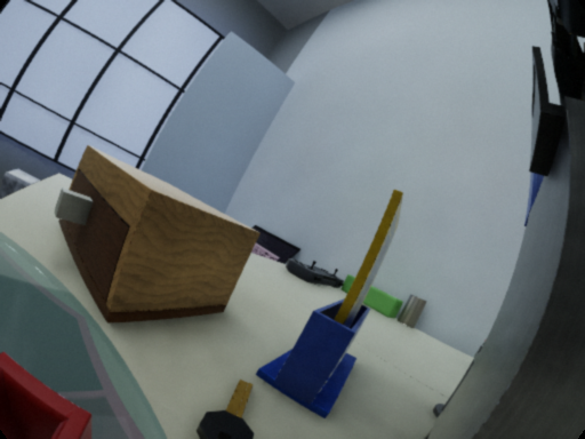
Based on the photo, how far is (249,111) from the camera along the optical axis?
143.9cm

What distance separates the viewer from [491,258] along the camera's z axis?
49.1 cm

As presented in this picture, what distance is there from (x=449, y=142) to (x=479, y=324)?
565 mm

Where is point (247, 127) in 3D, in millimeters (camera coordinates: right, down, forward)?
(-282, -574, 1459)

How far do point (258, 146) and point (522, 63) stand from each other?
1500 millimetres

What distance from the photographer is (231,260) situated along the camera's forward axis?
0.183 metres

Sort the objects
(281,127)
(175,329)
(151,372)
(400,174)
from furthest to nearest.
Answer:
1. (281,127)
2. (400,174)
3. (175,329)
4. (151,372)

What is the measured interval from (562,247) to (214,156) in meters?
1.499

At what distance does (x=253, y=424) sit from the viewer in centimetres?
8.7

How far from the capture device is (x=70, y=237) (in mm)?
138

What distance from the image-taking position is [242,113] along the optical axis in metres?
1.417

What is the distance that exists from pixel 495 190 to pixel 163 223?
0.768m

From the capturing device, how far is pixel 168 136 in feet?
3.933

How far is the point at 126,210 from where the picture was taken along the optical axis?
0.109 meters

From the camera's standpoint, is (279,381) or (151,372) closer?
(151,372)

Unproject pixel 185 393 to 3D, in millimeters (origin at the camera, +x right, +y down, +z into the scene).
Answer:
(-49, 80, 87)

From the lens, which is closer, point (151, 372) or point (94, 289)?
point (151, 372)
